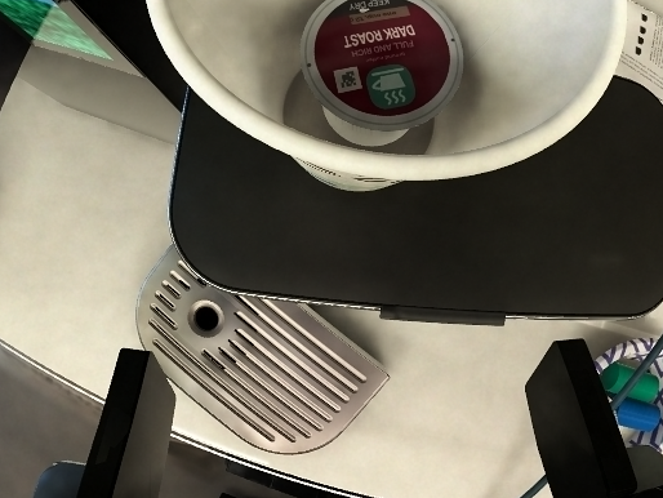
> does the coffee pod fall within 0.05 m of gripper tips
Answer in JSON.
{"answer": false}
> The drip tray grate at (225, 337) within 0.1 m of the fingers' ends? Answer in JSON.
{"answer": false}
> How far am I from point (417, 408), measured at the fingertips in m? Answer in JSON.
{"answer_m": 0.313}
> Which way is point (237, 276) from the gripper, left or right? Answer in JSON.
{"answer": "left"}
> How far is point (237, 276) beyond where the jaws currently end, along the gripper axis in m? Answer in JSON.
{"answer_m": 0.055}
